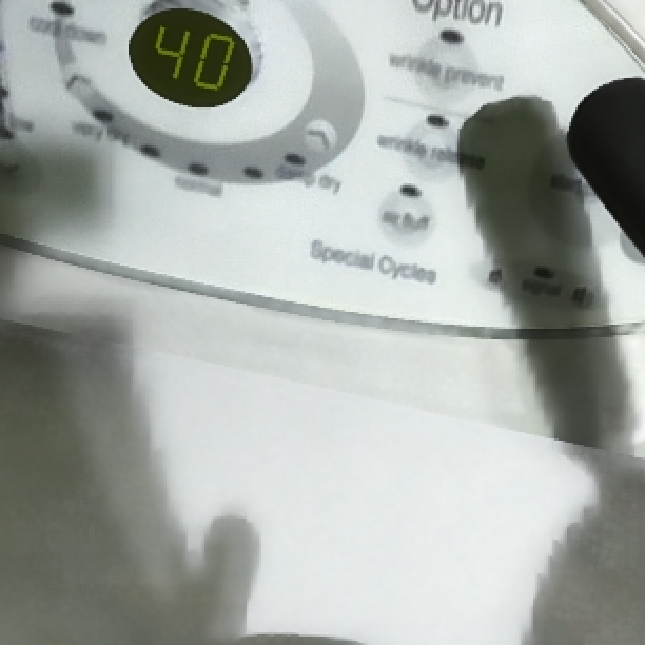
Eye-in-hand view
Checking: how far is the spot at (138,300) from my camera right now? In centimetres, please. 30.3 centimetres or so.
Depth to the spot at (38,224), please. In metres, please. About 0.296 metres from the camera.
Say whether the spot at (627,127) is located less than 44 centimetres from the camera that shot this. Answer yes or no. Yes.
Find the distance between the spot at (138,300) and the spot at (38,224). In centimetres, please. Approximately 3.8 centimetres.
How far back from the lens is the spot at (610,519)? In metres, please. Approximately 0.277 metres.
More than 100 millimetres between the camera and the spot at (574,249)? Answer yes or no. Yes.
